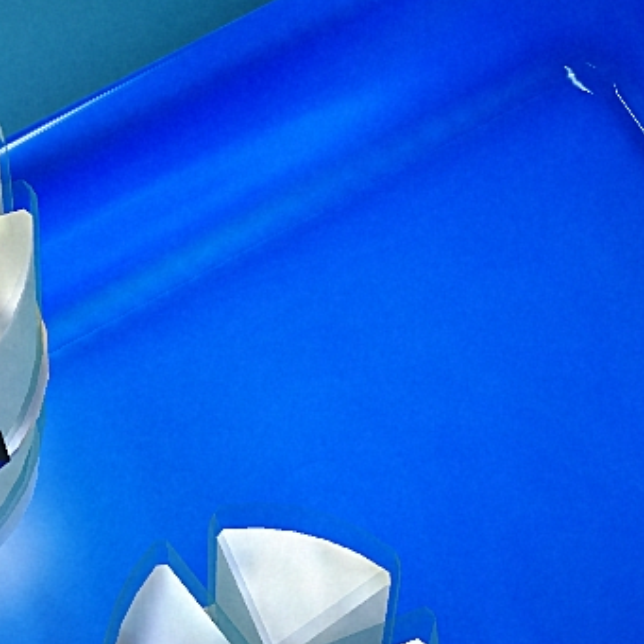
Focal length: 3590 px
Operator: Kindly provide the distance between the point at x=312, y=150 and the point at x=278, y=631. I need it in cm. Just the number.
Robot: 11.6
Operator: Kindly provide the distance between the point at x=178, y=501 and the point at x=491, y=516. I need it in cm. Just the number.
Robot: 4.7
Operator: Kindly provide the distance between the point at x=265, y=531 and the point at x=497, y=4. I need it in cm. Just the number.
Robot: 12.3
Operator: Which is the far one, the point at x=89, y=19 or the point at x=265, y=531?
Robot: point at x=89, y=19
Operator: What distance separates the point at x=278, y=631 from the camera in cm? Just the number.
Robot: 45.3
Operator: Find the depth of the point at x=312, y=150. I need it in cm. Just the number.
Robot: 54.8
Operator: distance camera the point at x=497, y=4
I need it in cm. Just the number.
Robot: 54.9
